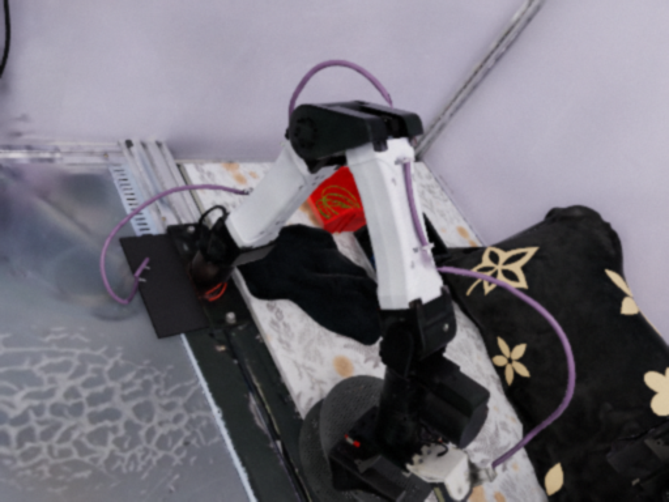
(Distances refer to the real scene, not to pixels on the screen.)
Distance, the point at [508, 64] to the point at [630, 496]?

944 millimetres

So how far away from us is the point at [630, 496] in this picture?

924 millimetres

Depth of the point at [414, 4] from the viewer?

1108 millimetres

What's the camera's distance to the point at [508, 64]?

1350 millimetres

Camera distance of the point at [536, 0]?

1250 millimetres

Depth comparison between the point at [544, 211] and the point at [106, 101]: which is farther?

the point at [544, 211]

